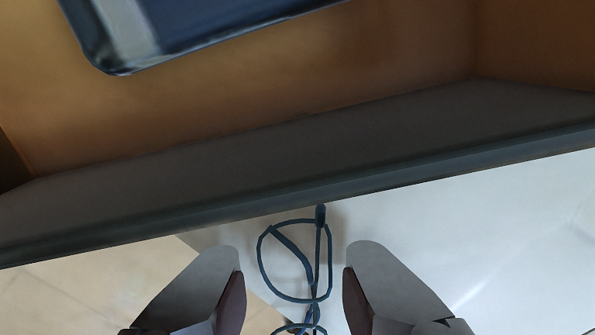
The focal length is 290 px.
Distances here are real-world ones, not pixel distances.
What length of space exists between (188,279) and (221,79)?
9.1 cm

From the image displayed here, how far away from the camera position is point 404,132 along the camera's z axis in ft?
0.282

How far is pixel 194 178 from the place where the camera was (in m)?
0.092

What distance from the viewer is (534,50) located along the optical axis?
98 mm

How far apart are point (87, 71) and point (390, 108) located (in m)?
0.135

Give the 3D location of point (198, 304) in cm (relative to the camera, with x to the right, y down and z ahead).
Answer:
(-4.0, 5.5, 11.8)

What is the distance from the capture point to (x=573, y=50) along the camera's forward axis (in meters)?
0.083

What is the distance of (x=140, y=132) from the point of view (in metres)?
0.145

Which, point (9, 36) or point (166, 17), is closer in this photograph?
point (166, 17)

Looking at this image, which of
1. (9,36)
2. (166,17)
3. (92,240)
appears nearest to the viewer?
(92,240)

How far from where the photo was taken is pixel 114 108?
5.52 inches

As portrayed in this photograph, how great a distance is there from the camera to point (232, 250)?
0.149m

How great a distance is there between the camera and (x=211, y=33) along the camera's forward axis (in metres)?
0.112

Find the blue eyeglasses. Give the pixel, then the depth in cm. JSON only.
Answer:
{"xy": [320, 213], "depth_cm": 14.6}

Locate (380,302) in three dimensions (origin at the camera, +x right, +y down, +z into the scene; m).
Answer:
(0.033, 0.053, 0.115)

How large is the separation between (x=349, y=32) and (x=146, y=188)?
0.102m

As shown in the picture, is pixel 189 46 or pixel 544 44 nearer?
pixel 544 44

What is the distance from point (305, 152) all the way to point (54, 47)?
0.127 m
